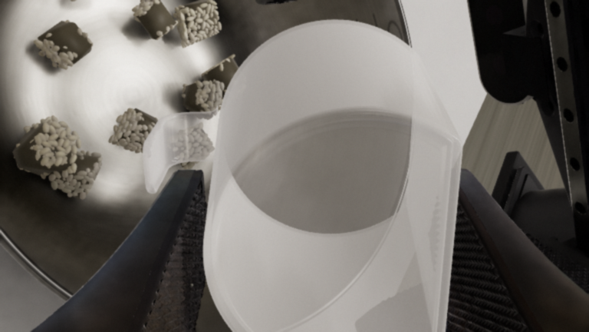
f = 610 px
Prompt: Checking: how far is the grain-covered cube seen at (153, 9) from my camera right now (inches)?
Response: ~11.5 inches.

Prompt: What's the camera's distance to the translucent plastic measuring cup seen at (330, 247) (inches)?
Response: ~4.6 inches.

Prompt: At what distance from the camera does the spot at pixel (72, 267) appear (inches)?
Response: ~9.5 inches.

